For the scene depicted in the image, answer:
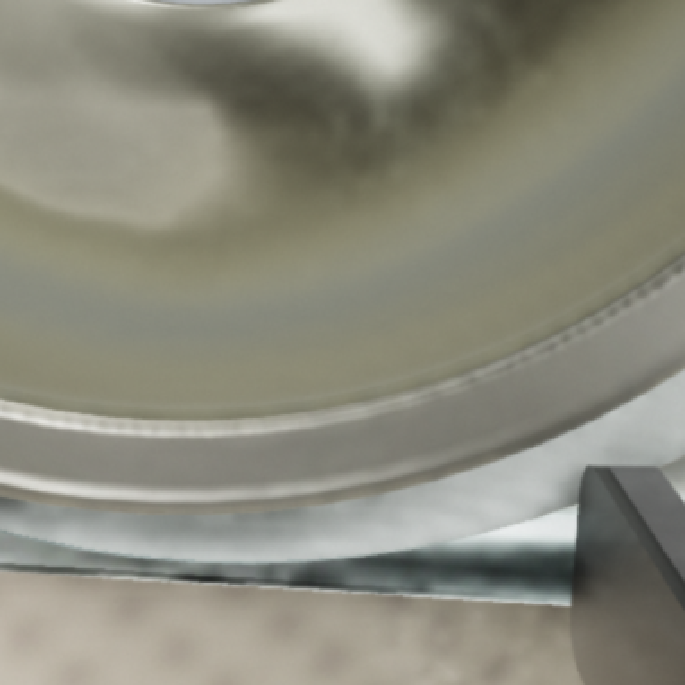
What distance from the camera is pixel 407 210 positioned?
0.475 feet

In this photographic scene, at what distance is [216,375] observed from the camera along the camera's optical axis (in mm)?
126

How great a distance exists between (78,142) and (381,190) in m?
0.032

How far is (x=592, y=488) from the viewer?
14.9 centimetres

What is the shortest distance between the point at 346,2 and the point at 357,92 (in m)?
0.010

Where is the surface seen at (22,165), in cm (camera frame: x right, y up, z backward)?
(-3.2, 1.8, -14.6)

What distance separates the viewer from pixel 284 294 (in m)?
0.140

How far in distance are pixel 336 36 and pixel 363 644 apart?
0.076 m

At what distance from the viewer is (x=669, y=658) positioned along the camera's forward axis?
0.123 metres

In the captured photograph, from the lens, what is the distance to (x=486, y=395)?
11.5 cm

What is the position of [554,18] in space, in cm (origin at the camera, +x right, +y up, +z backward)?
(2.2, 3.3, -14.8)

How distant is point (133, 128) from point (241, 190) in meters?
0.014

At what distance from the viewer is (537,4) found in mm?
149

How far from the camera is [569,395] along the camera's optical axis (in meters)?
0.115

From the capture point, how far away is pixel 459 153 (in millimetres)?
147

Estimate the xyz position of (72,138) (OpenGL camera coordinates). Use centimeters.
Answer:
(-2.8, 2.1, -14.9)

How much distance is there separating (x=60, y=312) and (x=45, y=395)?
0.066 ft
